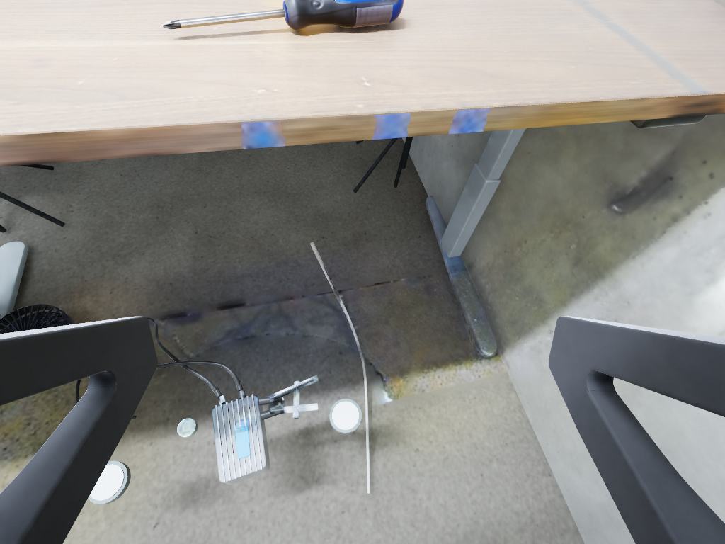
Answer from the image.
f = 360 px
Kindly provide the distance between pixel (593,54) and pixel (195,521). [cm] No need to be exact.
110 cm
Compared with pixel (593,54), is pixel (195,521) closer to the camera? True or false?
false
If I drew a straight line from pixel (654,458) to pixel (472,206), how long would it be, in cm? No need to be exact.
105 cm
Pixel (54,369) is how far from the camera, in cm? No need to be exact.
6 cm
